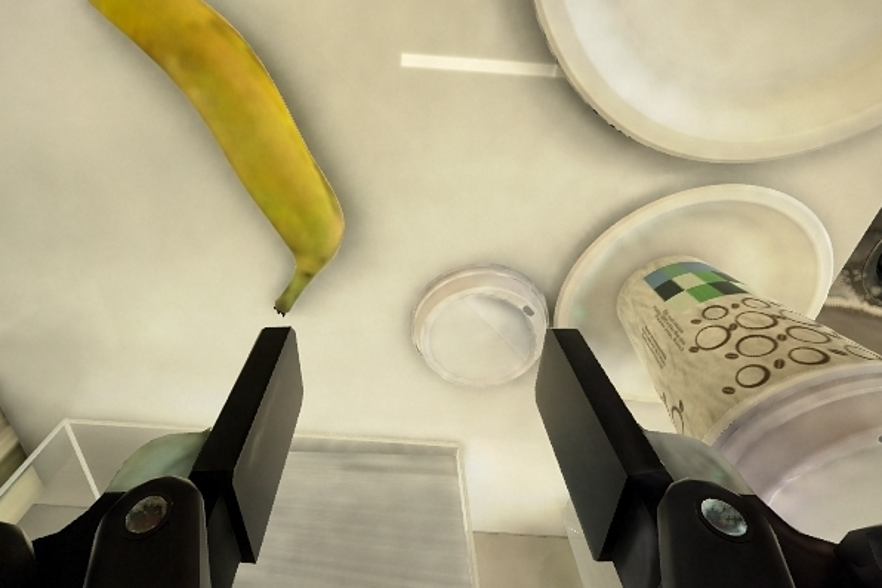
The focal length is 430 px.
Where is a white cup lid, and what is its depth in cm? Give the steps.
Position in the image: (511, 317)
Endpoints: (420, 354), (542, 293)
Size in pixels = sqrt((542 - 420)^2 + (354 - 293)^2) = 136 px
True size: about 8.3 cm
Distance = focal length * true size / size in pixels = 430 * 8.3 / 136 = 26.2 cm
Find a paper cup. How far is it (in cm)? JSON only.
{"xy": [705, 362], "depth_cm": 17.8}
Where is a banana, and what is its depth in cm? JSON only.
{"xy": [302, 202], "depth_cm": 20.3}
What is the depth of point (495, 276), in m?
0.248
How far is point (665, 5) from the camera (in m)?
0.187
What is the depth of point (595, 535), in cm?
6.9
